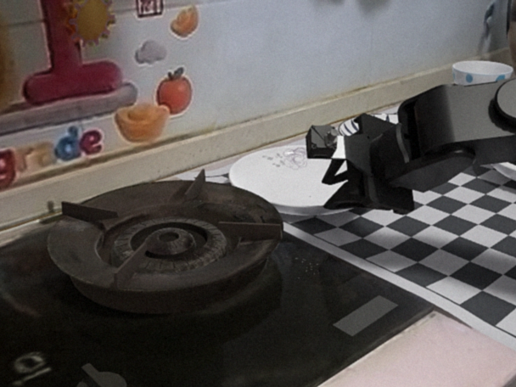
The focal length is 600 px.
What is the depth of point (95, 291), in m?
0.61
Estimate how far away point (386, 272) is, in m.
0.65
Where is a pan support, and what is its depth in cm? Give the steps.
Position in the image: (233, 213)
Edges: (61, 270), (282, 220)
Size in the image = √((282 - 61)² + (270 - 220)²) = 227 px
Actual size ≈ 24.3 cm
Distance from the camera = focal length · actual size / size in the image = 600 · 24.3 / 227 = 64.2 cm
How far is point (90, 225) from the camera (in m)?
0.69
